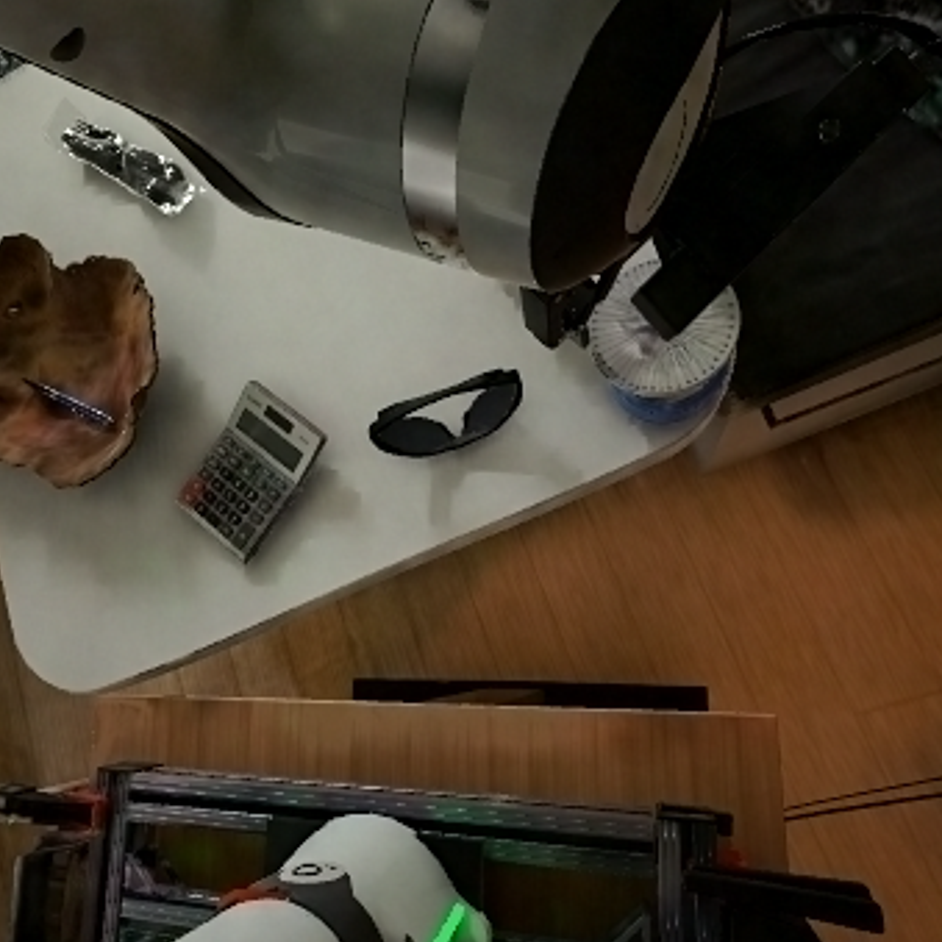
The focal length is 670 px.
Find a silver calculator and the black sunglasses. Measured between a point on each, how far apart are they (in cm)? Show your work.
Silver calculator: at (234, 493), depth: about 63.2 cm
Black sunglasses: at (434, 440), depth: about 60.2 cm
Offset in the image plane: about 19.5 cm
Depth offset = 63.2 - 60.2 = 3.0 cm
Straight-line distance = sqrt(offset in the image plane^2 + depth offset^2) = sqrt(19.5^2 + 3.0^2) = 19.7 cm
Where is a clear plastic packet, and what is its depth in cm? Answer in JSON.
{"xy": [126, 162], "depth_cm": 71.6}
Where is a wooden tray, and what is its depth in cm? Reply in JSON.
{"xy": [73, 329], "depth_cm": 71.2}
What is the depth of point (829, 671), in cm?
112.2
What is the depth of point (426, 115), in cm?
19.5
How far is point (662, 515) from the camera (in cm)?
123.4
